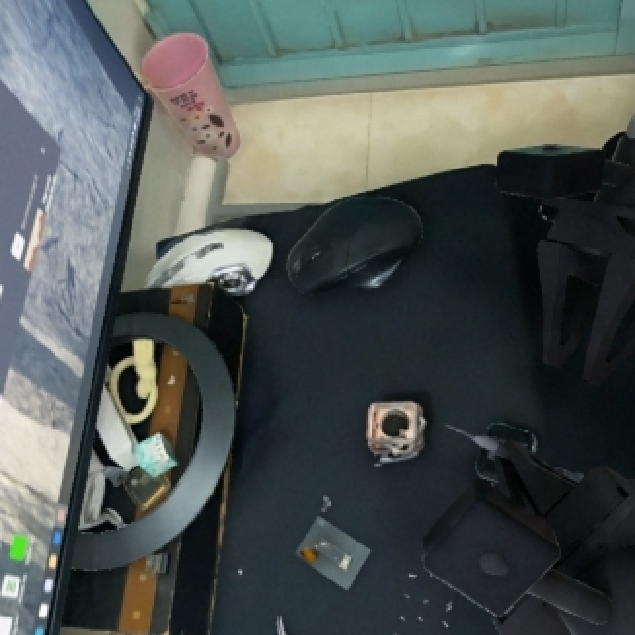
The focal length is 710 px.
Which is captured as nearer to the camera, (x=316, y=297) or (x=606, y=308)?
(x=606, y=308)

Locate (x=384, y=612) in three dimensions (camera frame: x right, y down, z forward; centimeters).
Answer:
(4.9, 21.6, 51.4)

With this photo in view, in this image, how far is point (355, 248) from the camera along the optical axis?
0.618 meters

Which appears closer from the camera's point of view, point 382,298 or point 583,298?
point 583,298

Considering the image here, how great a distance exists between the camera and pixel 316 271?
629 millimetres

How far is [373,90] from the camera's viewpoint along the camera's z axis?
1067 mm

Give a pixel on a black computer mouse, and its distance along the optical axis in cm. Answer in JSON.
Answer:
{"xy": [345, 244], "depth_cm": 62.0}

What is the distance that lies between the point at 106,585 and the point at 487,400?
0.323 m

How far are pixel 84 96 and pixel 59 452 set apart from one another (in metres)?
0.256

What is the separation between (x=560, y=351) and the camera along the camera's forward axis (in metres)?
0.466

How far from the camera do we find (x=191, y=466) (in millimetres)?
518

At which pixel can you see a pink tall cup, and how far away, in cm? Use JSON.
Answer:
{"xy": [207, 112], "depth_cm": 98.9}

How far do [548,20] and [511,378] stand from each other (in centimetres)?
58.4

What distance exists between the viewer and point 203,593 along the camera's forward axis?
0.530 metres

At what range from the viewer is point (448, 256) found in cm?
63.3

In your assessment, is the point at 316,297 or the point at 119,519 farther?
the point at 316,297

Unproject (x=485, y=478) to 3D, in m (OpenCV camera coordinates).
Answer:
(0.125, 0.120, 0.532)

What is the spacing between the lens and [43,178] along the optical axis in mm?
455

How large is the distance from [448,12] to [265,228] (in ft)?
1.503
